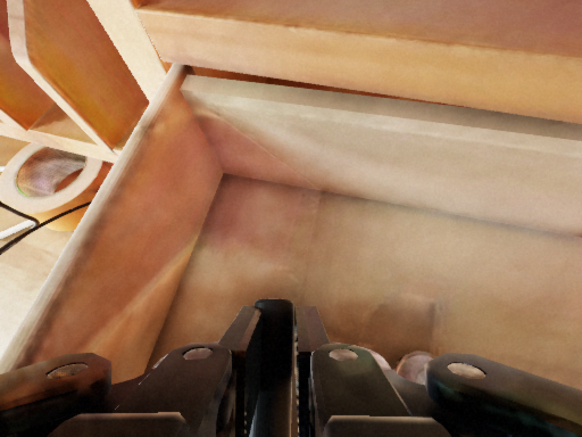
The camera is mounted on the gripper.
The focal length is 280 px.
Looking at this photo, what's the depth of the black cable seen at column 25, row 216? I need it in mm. 234 mm
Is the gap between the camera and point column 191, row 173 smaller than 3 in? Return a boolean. False
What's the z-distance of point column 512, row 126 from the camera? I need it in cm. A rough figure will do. 9 cm
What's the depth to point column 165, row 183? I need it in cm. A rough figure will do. 11 cm
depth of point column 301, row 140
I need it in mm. 112 mm
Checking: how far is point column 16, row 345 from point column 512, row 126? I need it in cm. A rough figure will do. 15 cm
